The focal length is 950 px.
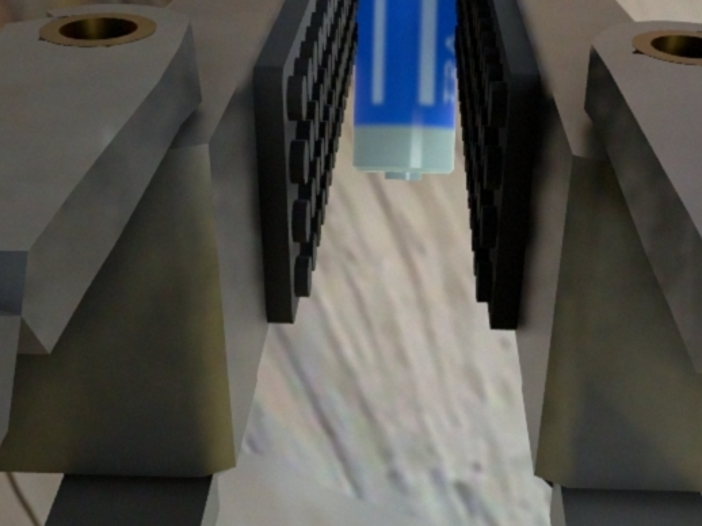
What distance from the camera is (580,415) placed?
5.6 centimetres

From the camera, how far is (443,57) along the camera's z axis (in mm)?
124

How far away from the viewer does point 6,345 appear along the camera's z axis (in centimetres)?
2.9

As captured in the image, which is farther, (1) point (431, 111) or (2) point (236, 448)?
(1) point (431, 111)

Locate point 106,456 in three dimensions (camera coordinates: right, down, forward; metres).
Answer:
(-0.015, 0.012, 0.059)

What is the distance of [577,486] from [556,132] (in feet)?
0.072

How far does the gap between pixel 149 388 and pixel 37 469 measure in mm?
10

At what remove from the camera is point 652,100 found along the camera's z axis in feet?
0.139

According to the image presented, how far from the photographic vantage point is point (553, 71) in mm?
60

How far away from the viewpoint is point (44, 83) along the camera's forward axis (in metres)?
0.044

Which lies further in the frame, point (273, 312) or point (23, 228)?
point (273, 312)

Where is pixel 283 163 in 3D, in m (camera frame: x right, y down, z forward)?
(-0.005, -0.007, 0.065)

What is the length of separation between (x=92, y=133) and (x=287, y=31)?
0.109 feet

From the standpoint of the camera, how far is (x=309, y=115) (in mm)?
74

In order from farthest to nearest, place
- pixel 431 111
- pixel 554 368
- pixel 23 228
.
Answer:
pixel 431 111 → pixel 554 368 → pixel 23 228

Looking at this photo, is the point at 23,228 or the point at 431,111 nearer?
the point at 23,228

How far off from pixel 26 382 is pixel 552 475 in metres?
0.032

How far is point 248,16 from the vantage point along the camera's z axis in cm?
7.0

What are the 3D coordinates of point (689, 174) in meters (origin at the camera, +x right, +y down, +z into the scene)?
(0.013, -0.003, 0.036)

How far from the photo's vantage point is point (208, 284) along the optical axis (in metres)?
0.054

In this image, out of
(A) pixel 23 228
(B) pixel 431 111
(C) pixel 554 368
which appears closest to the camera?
(A) pixel 23 228
